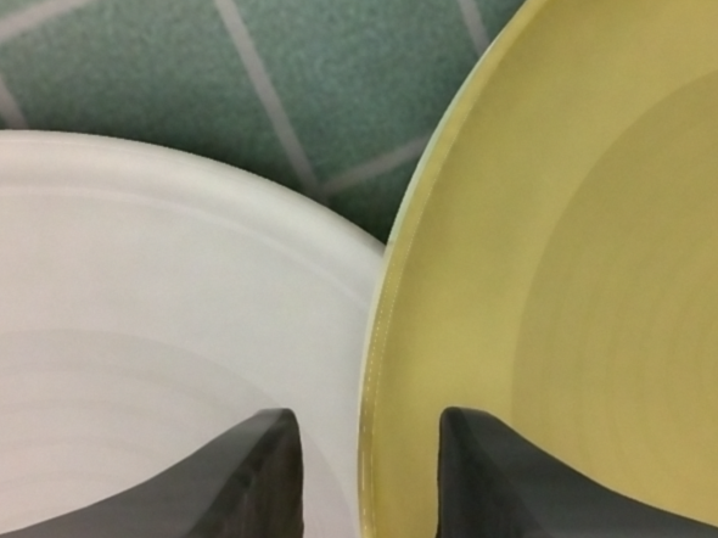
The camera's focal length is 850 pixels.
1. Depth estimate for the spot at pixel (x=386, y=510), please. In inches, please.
5.4in
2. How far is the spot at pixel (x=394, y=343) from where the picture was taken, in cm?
13.4cm
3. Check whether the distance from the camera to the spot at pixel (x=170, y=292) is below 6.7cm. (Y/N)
N
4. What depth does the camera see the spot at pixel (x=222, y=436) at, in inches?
3.7in
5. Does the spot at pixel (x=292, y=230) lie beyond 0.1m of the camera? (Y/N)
Y
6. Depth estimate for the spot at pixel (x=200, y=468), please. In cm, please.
8.4cm
